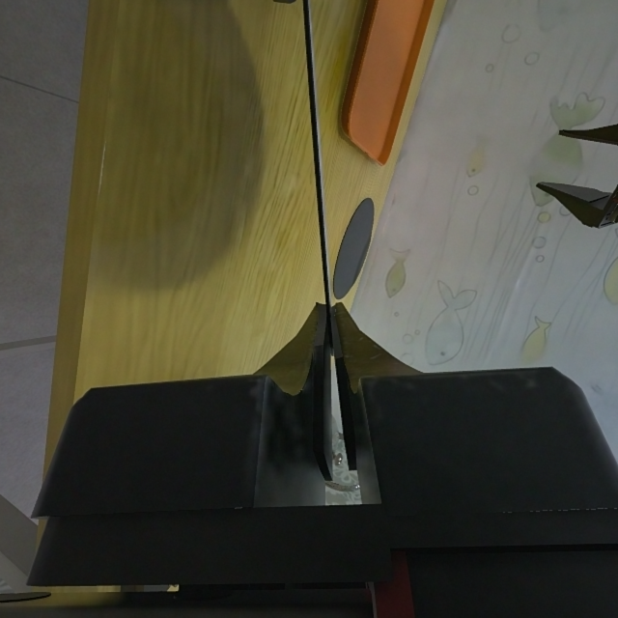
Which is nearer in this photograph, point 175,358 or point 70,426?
point 70,426

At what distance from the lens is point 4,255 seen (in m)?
0.77

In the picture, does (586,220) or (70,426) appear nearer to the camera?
(70,426)

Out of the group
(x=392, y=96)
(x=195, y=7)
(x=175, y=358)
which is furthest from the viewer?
(x=392, y=96)

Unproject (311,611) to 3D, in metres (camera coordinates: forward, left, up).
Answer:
(0.029, 0.000, -0.026)

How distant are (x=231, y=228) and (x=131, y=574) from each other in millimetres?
253

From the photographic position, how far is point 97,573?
0.089 ft

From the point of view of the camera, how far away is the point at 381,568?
0.03 meters

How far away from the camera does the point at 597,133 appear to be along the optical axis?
358 millimetres

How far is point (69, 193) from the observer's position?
851 millimetres

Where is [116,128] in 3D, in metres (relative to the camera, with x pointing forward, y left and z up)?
(0.158, 0.089, 0.083)

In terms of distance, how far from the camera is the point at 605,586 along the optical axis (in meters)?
0.03

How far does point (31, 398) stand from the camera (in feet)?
3.09

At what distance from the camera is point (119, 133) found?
0.16m

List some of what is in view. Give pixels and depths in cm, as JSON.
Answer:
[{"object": "orange tray", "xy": [390, 20], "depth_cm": 39.8}, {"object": "black disc", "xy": [307, 12], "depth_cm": 9.3}]

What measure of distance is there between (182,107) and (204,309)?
136mm

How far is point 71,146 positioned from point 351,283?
2.468ft

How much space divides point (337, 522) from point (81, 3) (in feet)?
3.63
